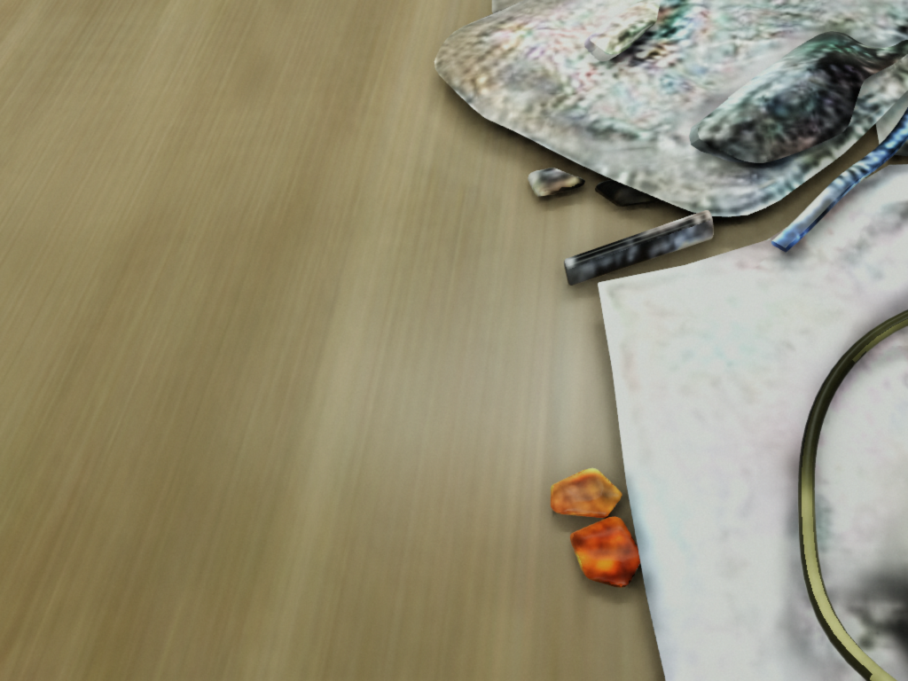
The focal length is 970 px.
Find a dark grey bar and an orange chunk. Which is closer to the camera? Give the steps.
Dark grey bar: pixel (644, 245), depth ≈ 37.2 cm
Orange chunk: pixel (598, 558), depth ≈ 29.8 cm
Depths: 29.8 < 37.2
Answer: orange chunk
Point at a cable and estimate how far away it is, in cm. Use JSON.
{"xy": [810, 544], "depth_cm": 27.2}
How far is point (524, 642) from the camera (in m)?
0.29
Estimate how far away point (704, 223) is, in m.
0.37
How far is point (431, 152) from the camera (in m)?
0.45
